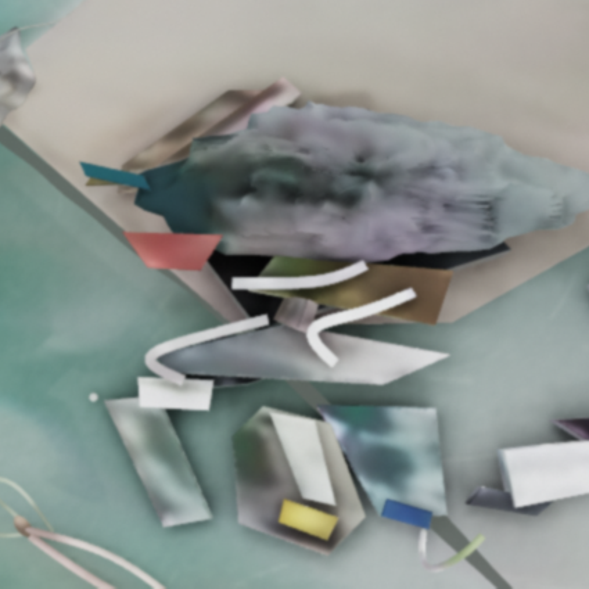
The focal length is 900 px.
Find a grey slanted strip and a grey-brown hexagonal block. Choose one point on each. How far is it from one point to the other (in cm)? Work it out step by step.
Grey slanted strip: at (158, 466), depth ≈ 66.7 cm
Grey-brown hexagonal block: at (273, 451), depth ≈ 65.7 cm
Offset in the image plane ≈ 8.6 cm
Depth offset = 66.7 - 65.7 = 1.0 cm
Distance = √(offset in the image plane² + depth offset²) = √(8.6² + 1.0²) = 8.7 cm
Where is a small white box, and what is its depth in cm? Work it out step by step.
Pixel: (548, 473)
Edges: (535, 444), (542, 511)
Span in the image = √((542 - 535)² + (511 - 444)²) = 67 px
True span ≈ 4.7 cm
Depth = focal length · true span / span in the image = 900 · 4.7 / 67 = 63.1 cm
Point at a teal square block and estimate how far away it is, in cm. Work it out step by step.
Pixel: (394, 470)
Edges: (367, 495), (440, 453)
Span in the image = √((440 - 367)² + (495 - 453)²) = 84 px
True span ≈ 6.1 cm
Depth = focal length · true span / span in the image = 900 · 6.1 / 84 = 65.4 cm
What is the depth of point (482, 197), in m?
0.64
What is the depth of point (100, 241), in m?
0.72
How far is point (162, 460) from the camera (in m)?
0.67
